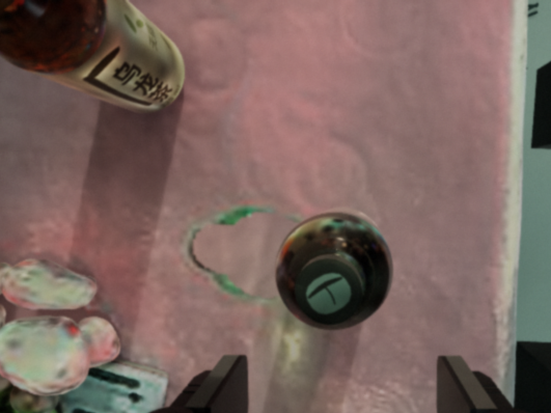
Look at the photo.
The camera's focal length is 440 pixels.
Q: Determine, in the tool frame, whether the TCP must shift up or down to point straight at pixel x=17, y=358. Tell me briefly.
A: Move down.
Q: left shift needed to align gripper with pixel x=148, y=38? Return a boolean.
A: true
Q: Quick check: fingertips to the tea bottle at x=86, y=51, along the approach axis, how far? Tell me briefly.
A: Estimated 102 millimeters.
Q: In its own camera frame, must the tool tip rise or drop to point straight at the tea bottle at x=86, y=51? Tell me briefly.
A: Looks like up.
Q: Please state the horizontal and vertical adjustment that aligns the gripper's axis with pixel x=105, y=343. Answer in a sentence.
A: It's 189 millimeters left and 59 millimeters down in the gripper's frame.
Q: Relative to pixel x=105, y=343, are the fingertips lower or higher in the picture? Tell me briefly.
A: The fingertips are lower in the picture.
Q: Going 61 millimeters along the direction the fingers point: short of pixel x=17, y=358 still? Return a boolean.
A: true
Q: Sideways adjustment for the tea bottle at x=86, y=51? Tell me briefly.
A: 137 millimeters left or so.
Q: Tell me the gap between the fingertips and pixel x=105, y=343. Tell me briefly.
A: The gap is 279 millimeters.
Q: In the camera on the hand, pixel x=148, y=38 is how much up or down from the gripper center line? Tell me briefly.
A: Should be 160 millimeters up.
